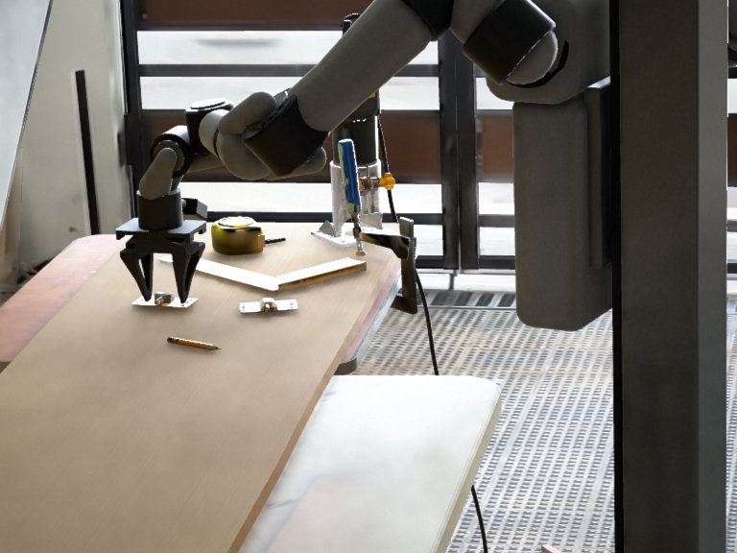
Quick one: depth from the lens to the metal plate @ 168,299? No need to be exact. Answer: That's 3.2 m.
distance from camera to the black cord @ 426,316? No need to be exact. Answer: Maybe 3.7 m.
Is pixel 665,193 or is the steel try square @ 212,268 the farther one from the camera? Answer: It would be the steel try square @ 212,268.
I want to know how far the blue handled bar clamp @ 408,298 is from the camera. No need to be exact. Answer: 3.3 m, roughly.
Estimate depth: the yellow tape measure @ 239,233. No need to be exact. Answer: That's 3.4 m.
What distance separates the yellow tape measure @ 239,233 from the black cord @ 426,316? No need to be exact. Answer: Looks like 0.4 m.
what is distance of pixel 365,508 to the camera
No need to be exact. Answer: Depth: 2.5 m.
